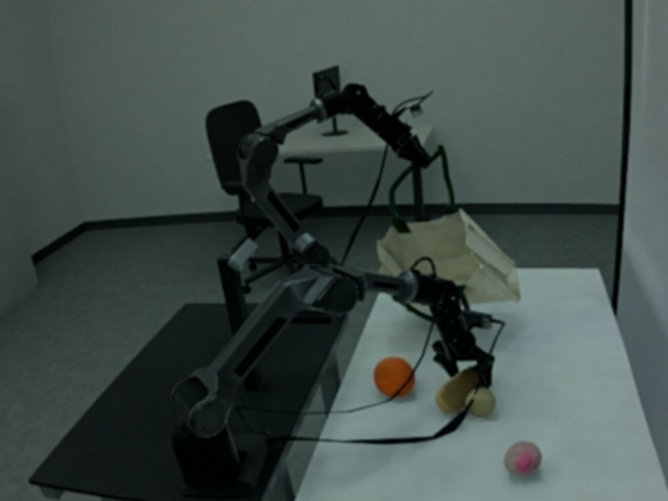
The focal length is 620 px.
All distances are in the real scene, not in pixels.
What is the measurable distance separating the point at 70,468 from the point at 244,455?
1.203 ft

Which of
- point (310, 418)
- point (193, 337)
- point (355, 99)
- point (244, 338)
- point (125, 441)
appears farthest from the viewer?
point (310, 418)

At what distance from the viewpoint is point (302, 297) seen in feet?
3.162

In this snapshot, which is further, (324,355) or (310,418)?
(310,418)

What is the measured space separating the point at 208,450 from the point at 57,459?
397mm

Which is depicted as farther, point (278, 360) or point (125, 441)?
point (278, 360)

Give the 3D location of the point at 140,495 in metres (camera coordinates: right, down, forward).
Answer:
(-0.342, 0.403, 0.965)

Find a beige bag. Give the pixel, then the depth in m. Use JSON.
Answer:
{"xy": [469, 260], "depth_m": 1.496}

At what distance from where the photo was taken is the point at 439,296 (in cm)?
112.6

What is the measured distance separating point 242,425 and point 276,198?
50.8 cm

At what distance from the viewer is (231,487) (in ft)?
3.088

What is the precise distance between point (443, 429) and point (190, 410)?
0.503 metres

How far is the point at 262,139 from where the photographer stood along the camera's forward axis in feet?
4.250

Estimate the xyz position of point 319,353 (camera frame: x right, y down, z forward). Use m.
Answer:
(-0.034, 0.225, 1.341)

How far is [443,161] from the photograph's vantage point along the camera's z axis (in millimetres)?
1364

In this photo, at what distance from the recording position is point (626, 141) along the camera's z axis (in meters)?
1.922

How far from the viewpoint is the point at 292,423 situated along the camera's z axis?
111.2 cm

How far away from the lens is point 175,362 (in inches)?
54.43
